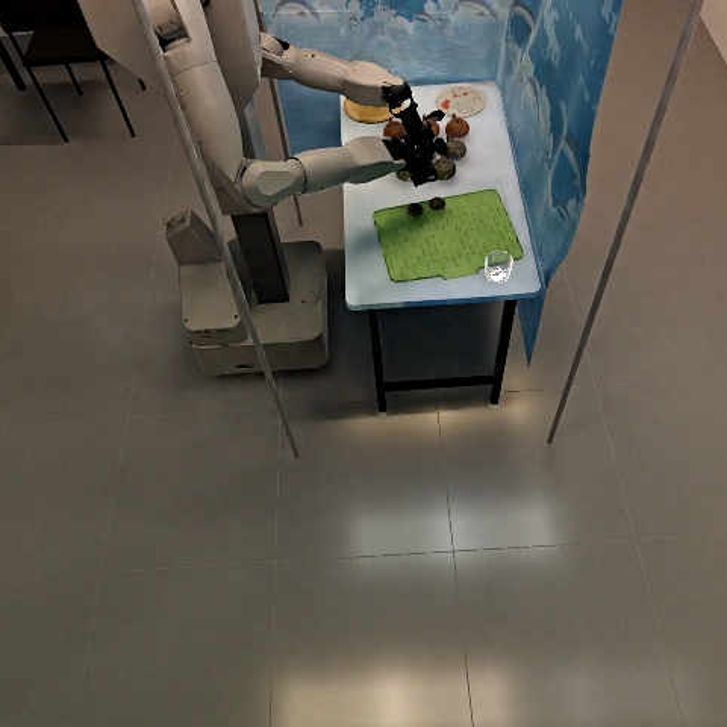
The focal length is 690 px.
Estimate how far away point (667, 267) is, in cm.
288.9
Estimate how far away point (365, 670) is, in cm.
211.7
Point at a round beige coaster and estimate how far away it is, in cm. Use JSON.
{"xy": [473, 105], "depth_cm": 240.4}
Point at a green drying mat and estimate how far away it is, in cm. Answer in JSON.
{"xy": [433, 234], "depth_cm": 208.5}
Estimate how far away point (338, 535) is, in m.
2.36
